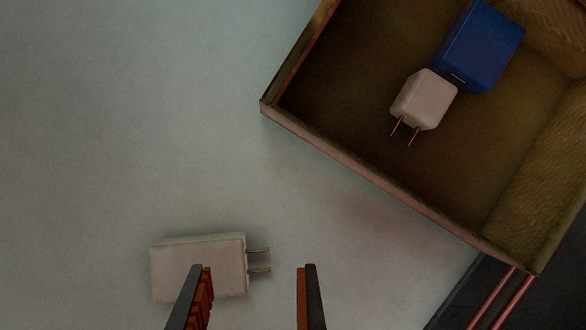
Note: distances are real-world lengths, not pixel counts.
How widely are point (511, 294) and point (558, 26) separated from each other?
6.63 inches

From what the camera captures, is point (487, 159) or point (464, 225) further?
point (487, 159)

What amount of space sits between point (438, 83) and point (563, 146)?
0.279ft

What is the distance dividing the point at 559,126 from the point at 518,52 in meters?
0.055

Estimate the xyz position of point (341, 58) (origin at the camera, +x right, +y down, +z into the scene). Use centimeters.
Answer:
(3.1, -6.8, 23.2)

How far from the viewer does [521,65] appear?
240mm

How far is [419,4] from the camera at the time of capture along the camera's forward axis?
23.4 centimetres

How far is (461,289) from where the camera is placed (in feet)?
0.781

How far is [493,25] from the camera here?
0.215 metres

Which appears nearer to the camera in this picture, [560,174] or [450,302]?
[560,174]

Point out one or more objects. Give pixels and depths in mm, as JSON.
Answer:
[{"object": "blue plug adapter", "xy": [480, 27], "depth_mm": 215}, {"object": "white plug adapter", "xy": [425, 95], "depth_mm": 210}]

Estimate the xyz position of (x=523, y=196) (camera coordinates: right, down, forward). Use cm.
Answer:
(14.1, 1.9, 22.2)

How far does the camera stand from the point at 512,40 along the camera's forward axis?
216mm

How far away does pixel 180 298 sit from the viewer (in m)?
0.122

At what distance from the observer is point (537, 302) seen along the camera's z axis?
0.792ft

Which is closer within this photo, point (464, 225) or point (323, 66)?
point (464, 225)

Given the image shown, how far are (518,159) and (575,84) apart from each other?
0.060 meters

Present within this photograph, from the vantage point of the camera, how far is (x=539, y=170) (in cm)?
22.2
